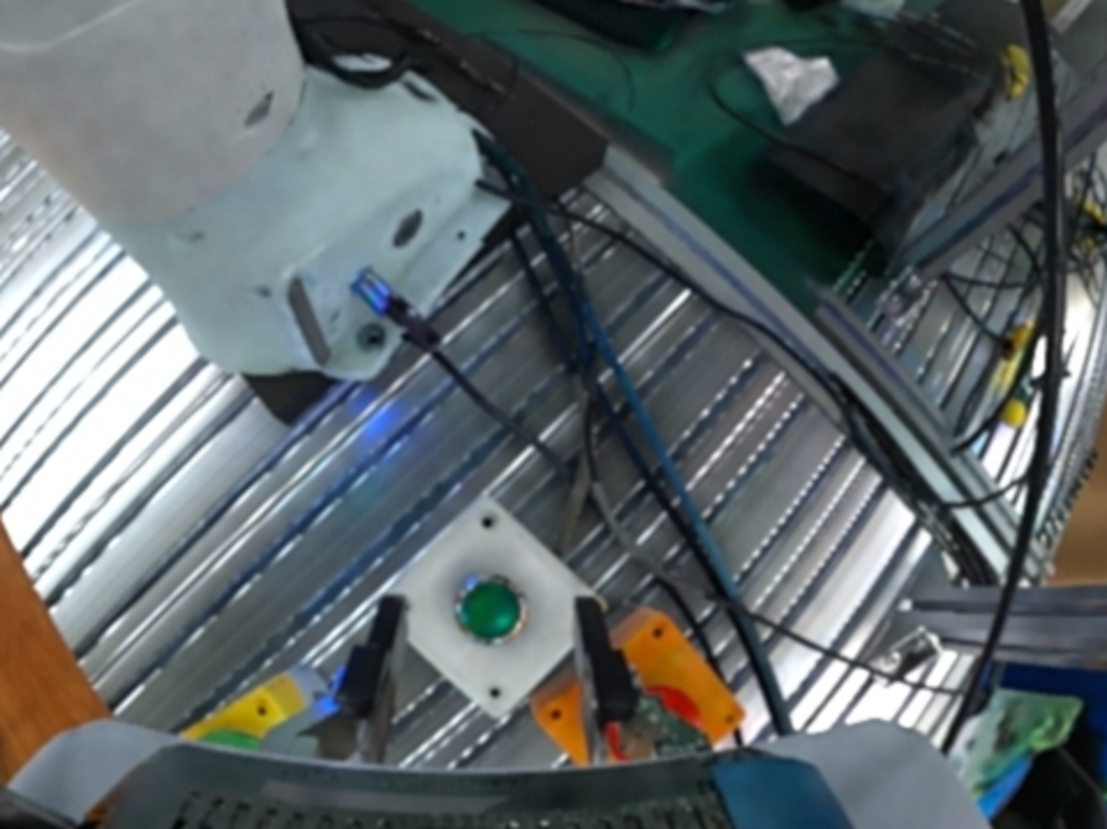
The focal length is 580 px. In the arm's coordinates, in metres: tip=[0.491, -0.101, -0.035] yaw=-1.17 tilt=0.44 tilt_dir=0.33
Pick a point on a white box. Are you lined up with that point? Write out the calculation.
White box: at (458, 608)
Where the gripper would land: (487, 610)
Error right in the image ≈ -0.011 m
Error up in the image ≈ 0.000 m
Image right, in the arm's axes = (cos(yaw), sin(yaw)) = (cos(-1.17), sin(-1.17)) = (0.390, -0.921)
Image up, in the arm's axes = (-sin(yaw), cos(yaw)) = (0.921, 0.390)
Move = error right × image right + error up × image up = -0.011 × (0.390, -0.921) + 0.000 × (0.921, 0.390) = (-0.004, 0.010) m
Goal = tip + move = (0.491, -0.101) + (-0.004, 0.010) = (0.487, -0.091) m
Distance to move = √((-0.004)² + 0.010²) = 0.011 m
Lined up (within 0.02 m)? 0.011 < 0.02, so yes
